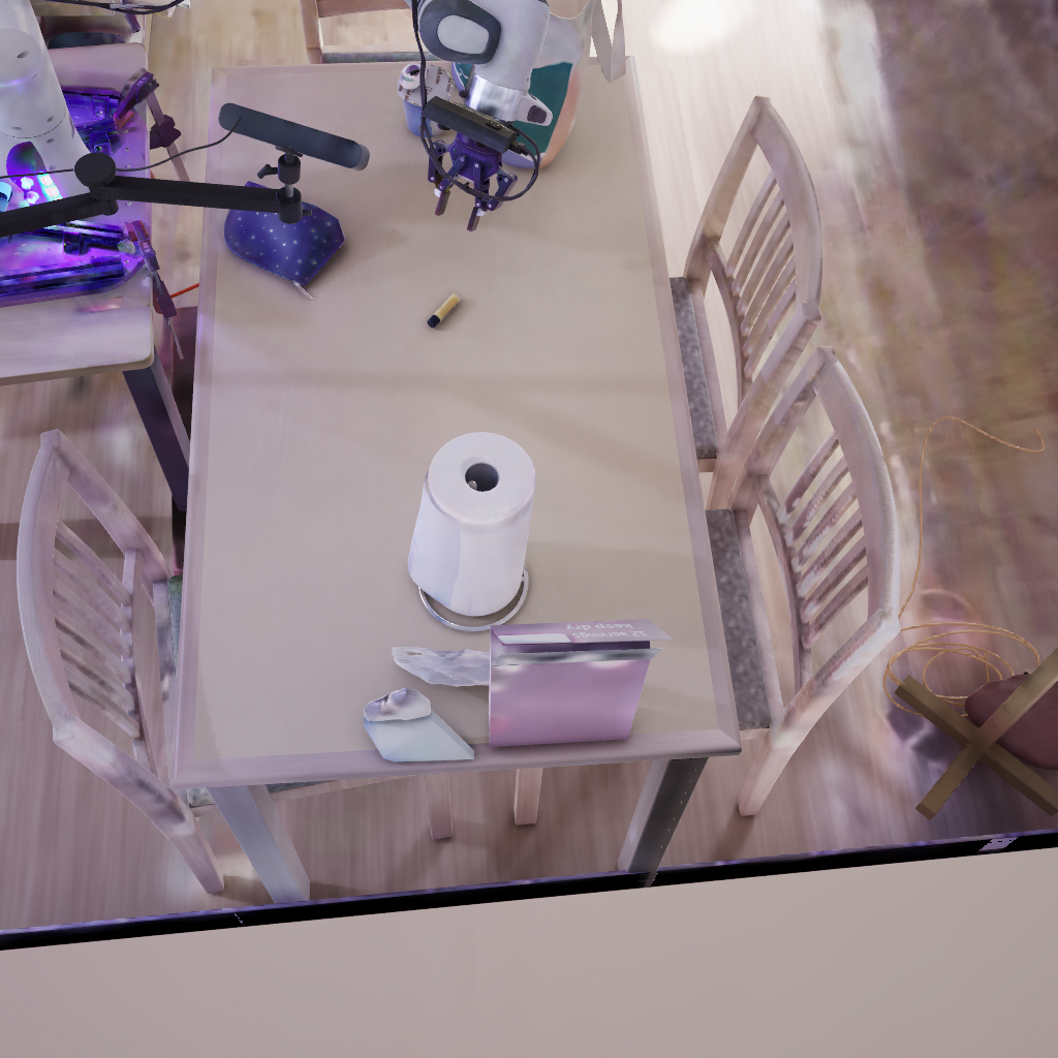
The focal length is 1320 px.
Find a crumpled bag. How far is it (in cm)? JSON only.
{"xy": [452, 671], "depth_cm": 171.7}
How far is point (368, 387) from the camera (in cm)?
203.5
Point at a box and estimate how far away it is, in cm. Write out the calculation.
Position in the image: (601, 697)
Endpoints: (488, 686), (644, 679)
Size in pixels = sqrt((644 - 488)**2 + (686 - 679)**2) = 156 px
Real size ~ 18.8 cm
Distance from the camera = focal length * real size / size in pixels = 1320 * 18.8 / 156 = 159.1 cm
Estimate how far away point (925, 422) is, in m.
2.967
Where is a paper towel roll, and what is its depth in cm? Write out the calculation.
Position in the image: (454, 536)
Endpoints: (418, 514), (528, 532)
Size in pixels = sqrt((528 - 418)**2 + (532 - 514)**2) = 111 px
Real size ~ 14.2 cm
Distance from the camera = focal length * real size / size in pixels = 1320 * 14.2 / 111 = 168.9 cm
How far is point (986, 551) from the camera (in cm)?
281.4
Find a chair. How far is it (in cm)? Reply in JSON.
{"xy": [34, 617], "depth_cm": 171.6}
